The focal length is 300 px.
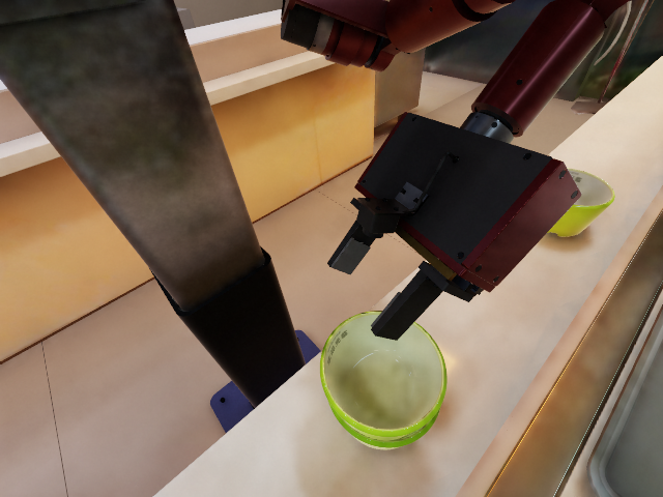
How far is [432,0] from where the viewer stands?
264 mm

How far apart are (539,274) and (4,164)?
1.394 meters

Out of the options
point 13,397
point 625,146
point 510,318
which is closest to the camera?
point 510,318

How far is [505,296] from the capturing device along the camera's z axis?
1.377 feet

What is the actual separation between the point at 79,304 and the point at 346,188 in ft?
5.075

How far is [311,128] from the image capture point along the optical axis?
173.1 cm

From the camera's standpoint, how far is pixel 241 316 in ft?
1.690

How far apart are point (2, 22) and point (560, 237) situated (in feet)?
2.210

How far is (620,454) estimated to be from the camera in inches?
7.68

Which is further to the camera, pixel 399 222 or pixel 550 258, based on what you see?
pixel 550 258

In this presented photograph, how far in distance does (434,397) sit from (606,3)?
0.301 m

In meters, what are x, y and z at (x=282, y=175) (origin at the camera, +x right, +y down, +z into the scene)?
(-0.291, -0.432, 1.762)

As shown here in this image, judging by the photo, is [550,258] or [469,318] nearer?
[469,318]

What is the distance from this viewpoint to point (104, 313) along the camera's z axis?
56.16 inches

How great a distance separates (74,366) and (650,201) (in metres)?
1.886

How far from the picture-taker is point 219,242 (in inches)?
16.38

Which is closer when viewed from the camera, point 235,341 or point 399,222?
point 399,222

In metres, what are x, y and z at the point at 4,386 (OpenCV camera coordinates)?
(-1.325, 0.561, 1.208)

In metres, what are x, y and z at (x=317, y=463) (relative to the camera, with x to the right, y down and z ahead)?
(-0.014, 0.218, 0.302)

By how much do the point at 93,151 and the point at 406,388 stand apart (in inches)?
14.67

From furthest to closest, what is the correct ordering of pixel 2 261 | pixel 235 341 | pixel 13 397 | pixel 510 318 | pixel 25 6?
pixel 13 397 → pixel 2 261 → pixel 235 341 → pixel 510 318 → pixel 25 6

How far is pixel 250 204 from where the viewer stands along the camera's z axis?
5.625 feet

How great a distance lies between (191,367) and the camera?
1205mm
